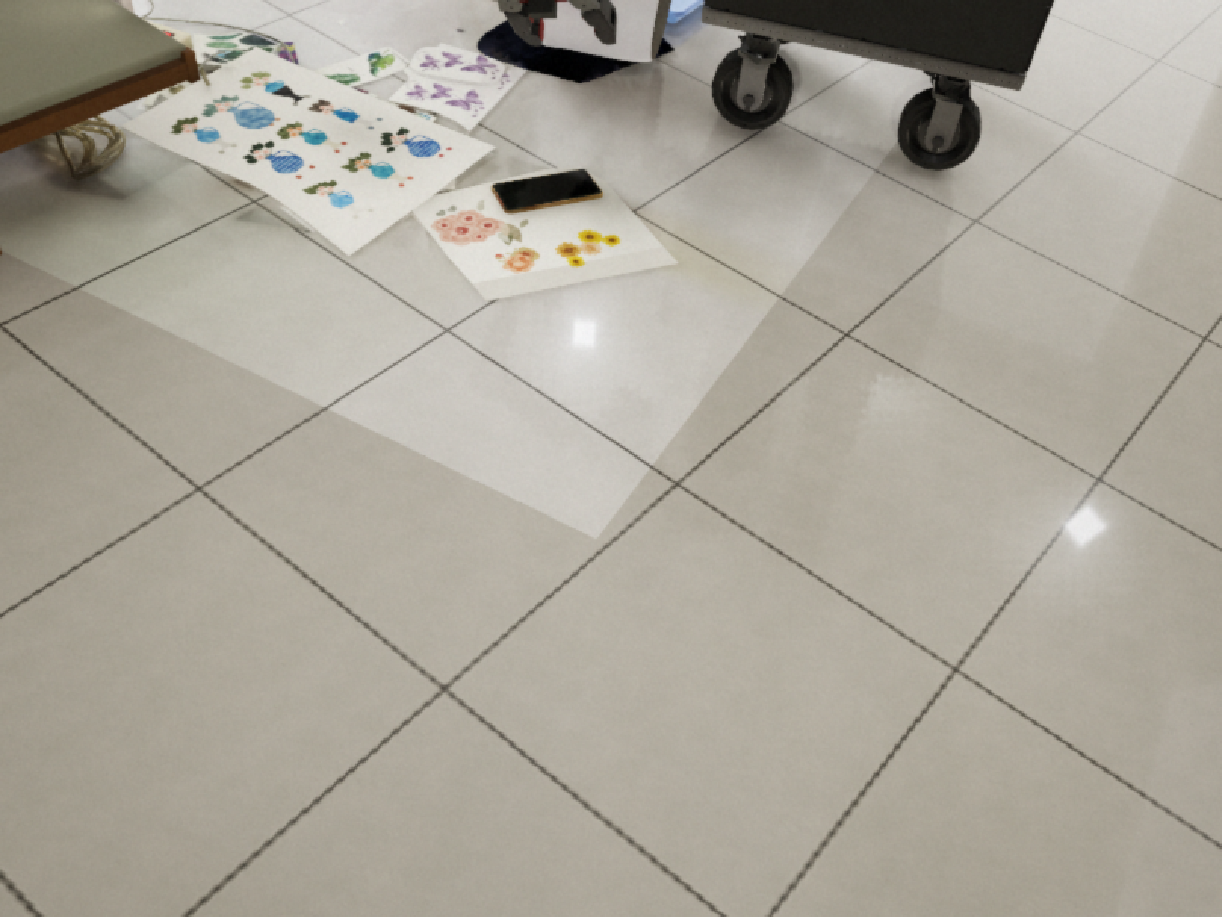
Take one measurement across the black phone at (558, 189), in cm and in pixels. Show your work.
Real size ≈ 16.9 cm
Edge pixels: (496, 199), (597, 183)
Size in pixels = √((597 − 496)² + (199 − 183)²) = 102 px
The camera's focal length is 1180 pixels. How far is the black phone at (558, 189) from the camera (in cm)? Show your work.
Distance = focal length × real size ÷ size in pixels = 1180 × 16.9 ÷ 102 = 195.5 cm
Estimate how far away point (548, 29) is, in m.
2.093
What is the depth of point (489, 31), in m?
2.216
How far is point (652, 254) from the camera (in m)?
1.815
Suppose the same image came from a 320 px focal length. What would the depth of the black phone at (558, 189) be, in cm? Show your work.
Distance = focal length × real size ÷ size in pixels = 320 × 16.9 ÷ 102 = 53.0 cm
